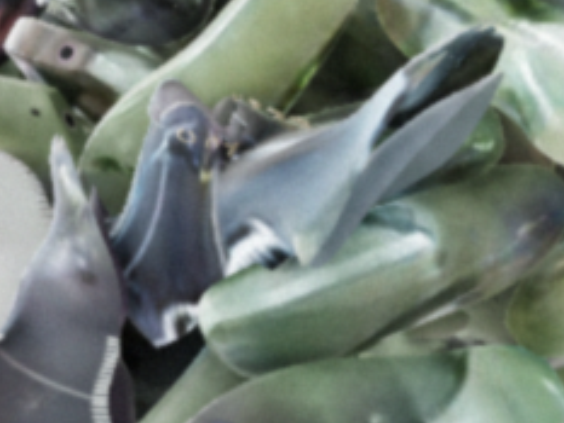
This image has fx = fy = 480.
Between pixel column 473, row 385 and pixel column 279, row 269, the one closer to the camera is pixel column 279, row 269.
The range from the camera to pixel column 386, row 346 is 47.8cm.
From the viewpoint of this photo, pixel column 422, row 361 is 29.5cm away.
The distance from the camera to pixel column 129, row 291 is 31.6cm.
